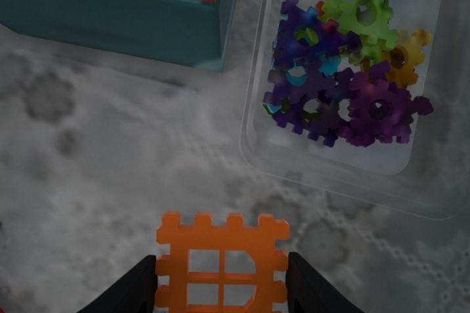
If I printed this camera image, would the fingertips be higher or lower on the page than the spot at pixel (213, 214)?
lower

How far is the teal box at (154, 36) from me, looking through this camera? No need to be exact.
~18 cm

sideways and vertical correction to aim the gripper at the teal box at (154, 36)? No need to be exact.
4 cm to the left and 7 cm up

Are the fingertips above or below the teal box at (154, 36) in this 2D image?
below

